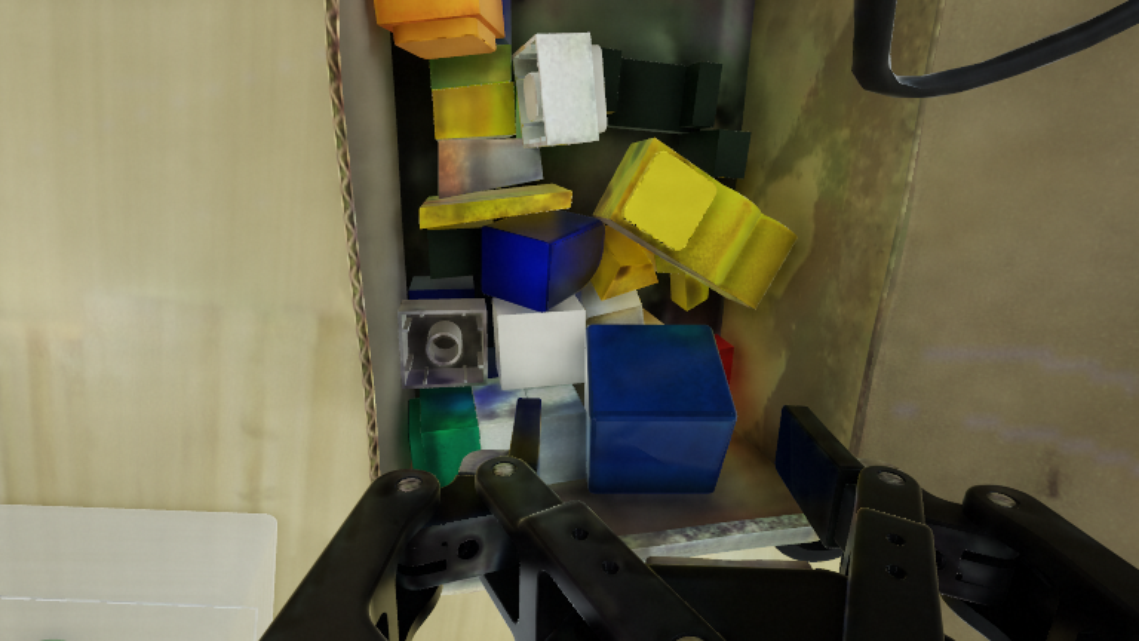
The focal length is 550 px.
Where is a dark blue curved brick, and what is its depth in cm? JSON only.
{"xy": [534, 251], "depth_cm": 19.8}
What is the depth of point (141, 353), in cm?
23.7
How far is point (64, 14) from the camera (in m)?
0.199
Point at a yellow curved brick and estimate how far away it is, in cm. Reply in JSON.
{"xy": [659, 186], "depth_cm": 19.0}
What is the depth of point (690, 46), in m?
0.240
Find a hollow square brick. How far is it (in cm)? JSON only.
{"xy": [427, 346], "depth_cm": 20.5}
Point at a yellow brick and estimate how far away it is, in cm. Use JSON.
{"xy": [473, 114], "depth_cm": 20.3}
